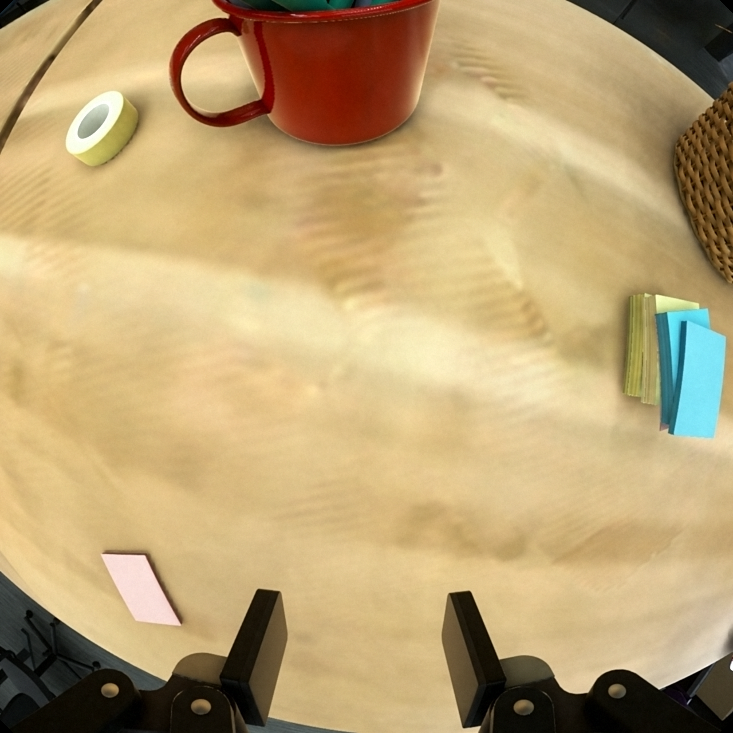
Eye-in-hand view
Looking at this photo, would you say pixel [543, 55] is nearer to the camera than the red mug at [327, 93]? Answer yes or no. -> No
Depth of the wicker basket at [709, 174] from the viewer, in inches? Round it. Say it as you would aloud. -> Four inches
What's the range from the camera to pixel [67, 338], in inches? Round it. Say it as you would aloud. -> Six inches
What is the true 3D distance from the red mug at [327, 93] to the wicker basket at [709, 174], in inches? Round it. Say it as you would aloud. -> Eight inches
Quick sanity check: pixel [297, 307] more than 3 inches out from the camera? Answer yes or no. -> Yes
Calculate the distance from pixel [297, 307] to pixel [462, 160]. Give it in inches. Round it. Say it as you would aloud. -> Four inches
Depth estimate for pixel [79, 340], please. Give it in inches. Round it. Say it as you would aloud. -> Six inches
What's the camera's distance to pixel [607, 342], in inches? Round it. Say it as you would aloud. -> Six inches
